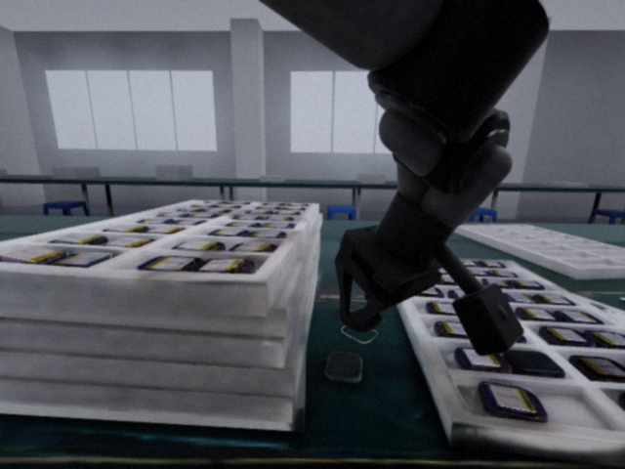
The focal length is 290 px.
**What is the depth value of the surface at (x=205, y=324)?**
Around 22.3 cm

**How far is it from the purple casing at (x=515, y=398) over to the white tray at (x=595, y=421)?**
Around 6.4 cm

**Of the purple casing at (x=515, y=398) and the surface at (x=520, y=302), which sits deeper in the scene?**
The surface at (x=520, y=302)

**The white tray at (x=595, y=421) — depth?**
Around 24.5 cm

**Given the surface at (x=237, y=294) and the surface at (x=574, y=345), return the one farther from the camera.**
The surface at (x=574, y=345)

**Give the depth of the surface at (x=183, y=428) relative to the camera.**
Around 24.6 cm

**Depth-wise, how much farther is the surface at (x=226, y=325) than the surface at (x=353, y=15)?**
Around 10.7 cm

